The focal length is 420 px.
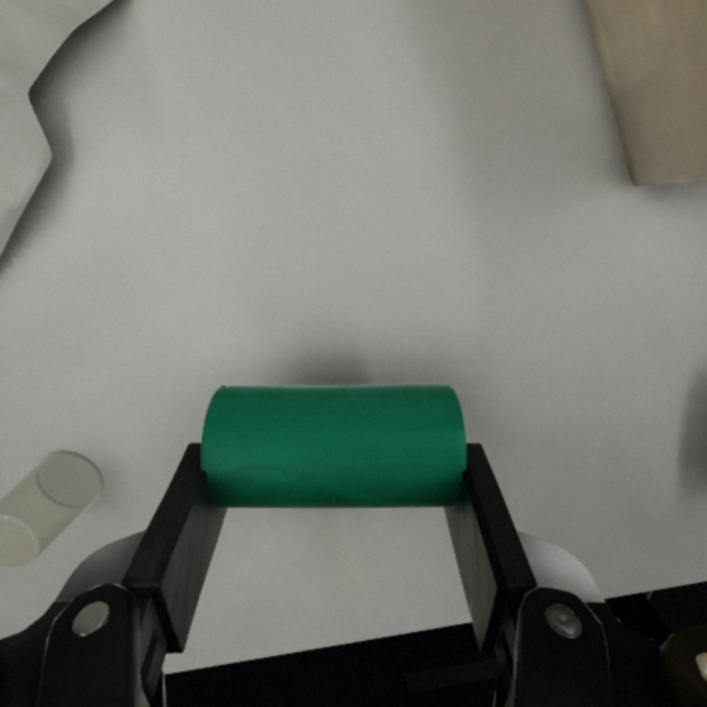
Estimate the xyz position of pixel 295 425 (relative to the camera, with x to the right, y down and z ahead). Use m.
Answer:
(-0.013, 0.016, 0.095)

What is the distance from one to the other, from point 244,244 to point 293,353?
3.9 cm

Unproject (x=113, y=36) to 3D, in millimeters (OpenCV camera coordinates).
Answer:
(-66, -88, 112)

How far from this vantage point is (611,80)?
0.12 m

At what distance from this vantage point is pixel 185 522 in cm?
8.2

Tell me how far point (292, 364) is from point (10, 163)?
98mm

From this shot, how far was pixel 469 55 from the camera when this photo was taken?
115 mm

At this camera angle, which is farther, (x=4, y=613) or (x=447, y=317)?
(x=4, y=613)

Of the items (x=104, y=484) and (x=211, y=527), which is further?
(x=104, y=484)

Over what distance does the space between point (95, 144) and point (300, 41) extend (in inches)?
2.62

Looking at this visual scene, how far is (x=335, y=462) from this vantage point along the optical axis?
93mm

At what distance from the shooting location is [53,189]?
12.4cm

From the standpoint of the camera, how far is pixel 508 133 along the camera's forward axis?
0.12m

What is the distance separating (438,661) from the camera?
3.772ft

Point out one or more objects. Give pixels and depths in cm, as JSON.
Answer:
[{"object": "translucent cylinder", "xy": [26, 524], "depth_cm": 12.5}, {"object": "green block", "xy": [298, 424], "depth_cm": 9.5}]

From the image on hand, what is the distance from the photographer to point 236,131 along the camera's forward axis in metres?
0.12

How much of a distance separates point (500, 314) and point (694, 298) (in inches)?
2.51
